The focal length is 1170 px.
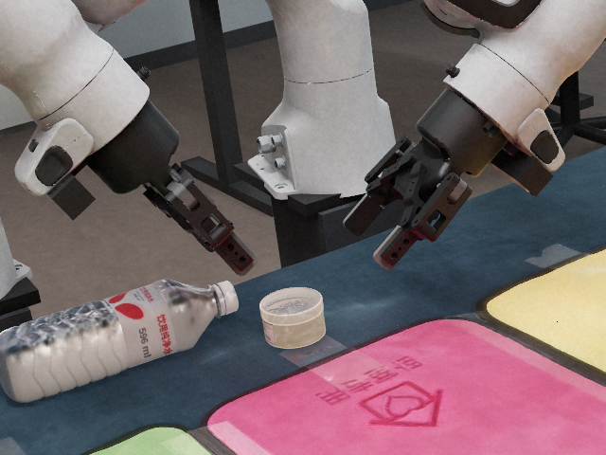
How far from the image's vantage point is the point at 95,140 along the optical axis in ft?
3.066

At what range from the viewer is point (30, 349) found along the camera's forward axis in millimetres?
1037

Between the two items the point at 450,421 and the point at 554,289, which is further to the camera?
the point at 554,289

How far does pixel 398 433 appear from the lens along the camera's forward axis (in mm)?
926

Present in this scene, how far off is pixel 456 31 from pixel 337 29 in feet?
0.749

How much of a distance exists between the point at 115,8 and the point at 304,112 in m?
0.464

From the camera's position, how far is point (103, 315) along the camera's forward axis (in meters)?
1.067

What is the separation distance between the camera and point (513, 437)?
90.1cm

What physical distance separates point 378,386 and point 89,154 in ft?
1.022

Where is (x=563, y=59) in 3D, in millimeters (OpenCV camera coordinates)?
(231, -149, 1034)

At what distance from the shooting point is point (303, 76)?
4.518 ft

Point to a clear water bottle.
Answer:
(124, 317)

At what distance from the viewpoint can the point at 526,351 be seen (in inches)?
40.22

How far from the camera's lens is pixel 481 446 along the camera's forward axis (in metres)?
0.895

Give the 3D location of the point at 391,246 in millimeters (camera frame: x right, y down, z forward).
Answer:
(79, 17, 1036)

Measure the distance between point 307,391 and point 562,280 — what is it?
0.298 metres

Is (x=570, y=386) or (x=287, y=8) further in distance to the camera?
(x=287, y=8)

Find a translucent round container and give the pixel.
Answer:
(281, 340)

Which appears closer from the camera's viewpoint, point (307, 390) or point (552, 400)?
point (552, 400)
